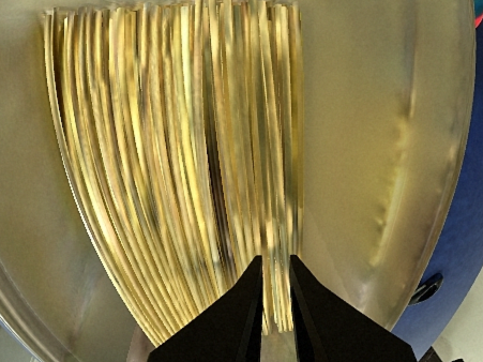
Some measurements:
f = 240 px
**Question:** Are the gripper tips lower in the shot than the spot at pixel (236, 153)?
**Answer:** yes

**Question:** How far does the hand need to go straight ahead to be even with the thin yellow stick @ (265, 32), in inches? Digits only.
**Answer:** 1.0

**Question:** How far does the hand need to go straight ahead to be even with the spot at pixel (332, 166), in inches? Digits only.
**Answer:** 0.6

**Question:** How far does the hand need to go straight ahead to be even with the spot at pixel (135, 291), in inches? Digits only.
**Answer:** 0.2

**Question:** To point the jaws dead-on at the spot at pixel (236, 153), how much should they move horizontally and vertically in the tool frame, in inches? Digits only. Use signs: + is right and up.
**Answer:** (-0.7, 1.9)

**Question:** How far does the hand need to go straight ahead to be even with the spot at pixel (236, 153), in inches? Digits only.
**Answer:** 1.0

